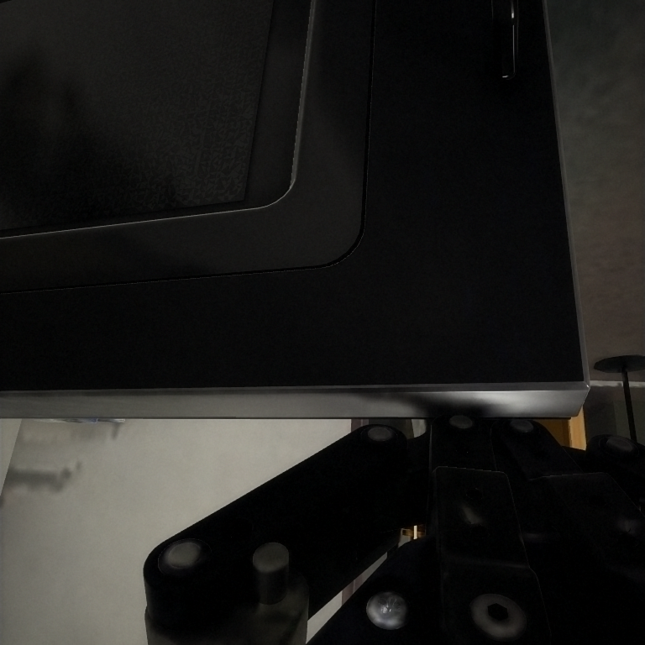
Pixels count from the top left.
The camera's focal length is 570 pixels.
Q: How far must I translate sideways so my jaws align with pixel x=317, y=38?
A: 0.041 meters to the left.
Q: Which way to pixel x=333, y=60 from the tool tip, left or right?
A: From what I can see, left.
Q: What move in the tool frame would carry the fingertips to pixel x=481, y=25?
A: The gripper should go 0.001 meters to the right, 0.096 meters up and 0.007 meters forward.
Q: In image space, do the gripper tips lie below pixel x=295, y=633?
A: No.
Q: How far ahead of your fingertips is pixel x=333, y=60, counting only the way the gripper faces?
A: About 0.015 meters.
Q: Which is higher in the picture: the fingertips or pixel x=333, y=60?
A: In the picture, pixel x=333, y=60 appears higher than the fingertips.
